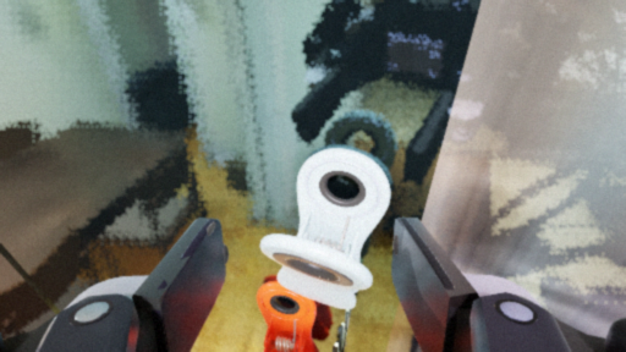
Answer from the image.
- Depth of the clamp at pixel column 314, row 274 from the viewer? No need to be exact. Spell it out.
- Ten centimetres.
- Depth of the spot at column 256, row 199 from the viewer? No need to be exact. Spell it out.
- Fourteen centimetres.
- Depth of the spot at column 576, row 257 from the viewer? No need to be exact. Spell it out.
- Ten centimetres.
- Depth of the spot at column 38, row 157 from the viewer? No need to be exact. Spell it out.
- Seventeen centimetres.
- Depth of the spot at column 16, row 25 from the viewer? No need to be exact. Spell it out.
- Twelve centimetres.
- Depth of the spot at column 307, row 279 from the viewer? No need to be exact. Spell it out.
- Eleven centimetres.
- If I'm looking through this camera, how far away is the spot at column 43, row 181? No need to be exact. Spell it out.
- Nineteen centimetres.
